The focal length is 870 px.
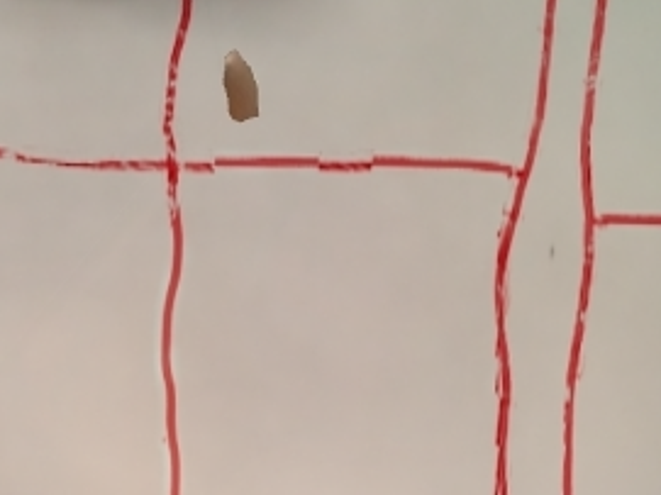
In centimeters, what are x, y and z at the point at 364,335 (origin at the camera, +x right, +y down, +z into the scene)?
(0.9, 2.4, 24.3)

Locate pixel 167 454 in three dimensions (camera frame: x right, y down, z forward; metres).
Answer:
(-0.045, 0.057, 0.232)

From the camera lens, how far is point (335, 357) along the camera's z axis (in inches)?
9.49

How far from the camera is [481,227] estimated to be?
0.249 metres

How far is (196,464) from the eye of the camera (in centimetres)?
23.4

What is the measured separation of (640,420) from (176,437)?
0.419 ft

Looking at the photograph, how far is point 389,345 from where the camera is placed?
244mm

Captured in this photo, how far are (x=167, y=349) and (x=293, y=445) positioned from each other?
44 millimetres

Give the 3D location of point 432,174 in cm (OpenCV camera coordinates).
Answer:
(2.7, -1.9, 24.7)

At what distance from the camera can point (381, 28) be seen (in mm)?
245

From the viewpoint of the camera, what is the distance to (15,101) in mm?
228

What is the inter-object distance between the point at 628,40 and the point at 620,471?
0.117 metres

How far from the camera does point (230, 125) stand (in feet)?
0.780

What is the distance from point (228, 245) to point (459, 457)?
0.284ft

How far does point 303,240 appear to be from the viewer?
0.240 m

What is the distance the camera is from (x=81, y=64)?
0.231 m
